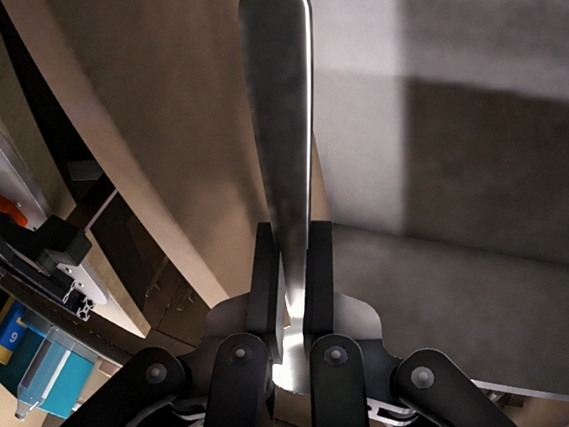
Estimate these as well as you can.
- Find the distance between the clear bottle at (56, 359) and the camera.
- 88.0 centimeters
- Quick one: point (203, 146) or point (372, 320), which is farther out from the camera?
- point (203, 146)
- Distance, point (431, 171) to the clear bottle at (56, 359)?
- 100.8 centimeters
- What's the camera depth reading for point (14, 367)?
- 93.7 centimeters
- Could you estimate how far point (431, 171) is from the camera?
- 19.0 centimeters
